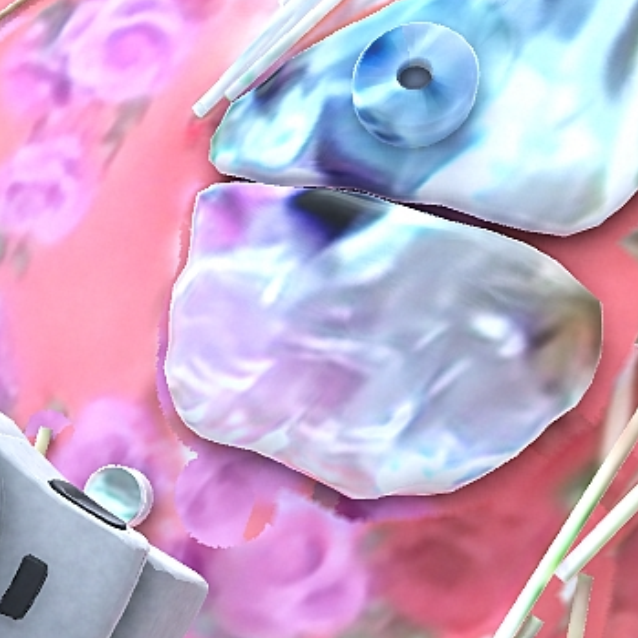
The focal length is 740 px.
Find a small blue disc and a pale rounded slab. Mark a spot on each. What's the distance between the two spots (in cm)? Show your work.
Small blue disc: at (403, 88), depth ≈ 47.4 cm
Pale rounded slab: at (372, 335), depth ≈ 45.1 cm
Difference in the image plane ≈ 16.0 cm
Depth difference = 47.4 - 45.1 = 2.3 cm
Straight-line distance = √(difference in the image plane² + depth difference²) = √(16.0² + 2.3²) = 16.2 cm
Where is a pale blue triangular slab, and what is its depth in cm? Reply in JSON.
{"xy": [585, 48], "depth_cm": 47.7}
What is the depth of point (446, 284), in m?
0.450
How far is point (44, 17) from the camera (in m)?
0.596
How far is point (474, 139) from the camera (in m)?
0.480
